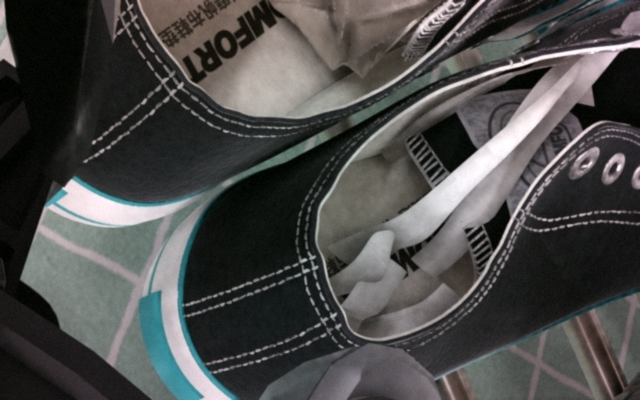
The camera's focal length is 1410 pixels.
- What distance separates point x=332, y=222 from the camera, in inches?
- It's about 15.4 inches away.
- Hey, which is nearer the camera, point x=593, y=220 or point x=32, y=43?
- Point x=32, y=43 sits closer.
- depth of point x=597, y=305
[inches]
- Depth: 16.6 inches.
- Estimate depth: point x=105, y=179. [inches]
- It's about 13.2 inches away.
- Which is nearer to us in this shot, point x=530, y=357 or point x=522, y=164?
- Point x=522, y=164 is closer to the camera.
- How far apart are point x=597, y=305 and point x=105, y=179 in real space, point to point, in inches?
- Estimated: 6.5 inches.
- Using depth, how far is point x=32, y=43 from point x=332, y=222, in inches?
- Around 11.4 inches, point to point.
